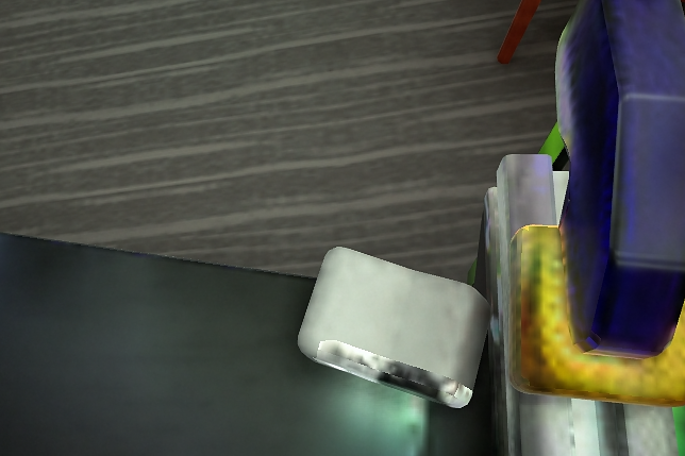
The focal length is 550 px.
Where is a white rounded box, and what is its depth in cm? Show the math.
Pixel: (417, 316)
Opposite edges: (311, 296), (481, 353)
Size in pixels = √((481 - 311)² + (353 - 296)²) = 179 px
Actual size ≈ 4.6 cm
Depth = focal length × actual size / size in pixels = 550 × 4.6 / 179 = 14.1 cm
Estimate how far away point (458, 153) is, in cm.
101.2
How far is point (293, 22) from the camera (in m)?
1.18
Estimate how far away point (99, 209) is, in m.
1.09
